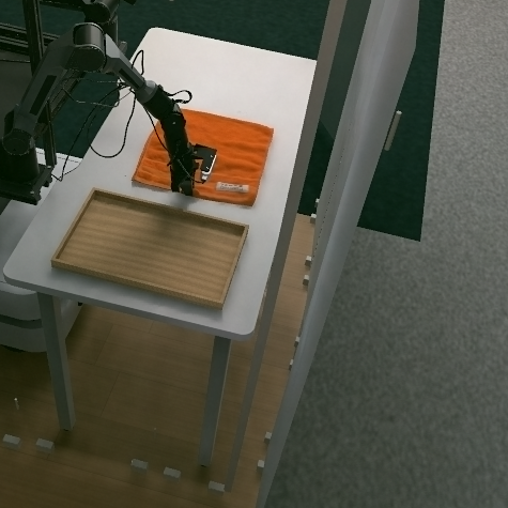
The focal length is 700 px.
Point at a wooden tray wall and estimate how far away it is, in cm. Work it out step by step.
Position in the image: (68, 266)
Edge pixels: (51, 261), (219, 304)
Span in the image = sqrt((219 - 51)**2 + (304 - 261)**2) = 173 px
True span ~ 40.0 cm
Depth = focal length * true span / span in the image = 700 * 40.0 / 173 = 161.8 cm
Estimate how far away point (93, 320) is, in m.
2.492
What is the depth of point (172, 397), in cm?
231.8
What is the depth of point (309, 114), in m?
1.104
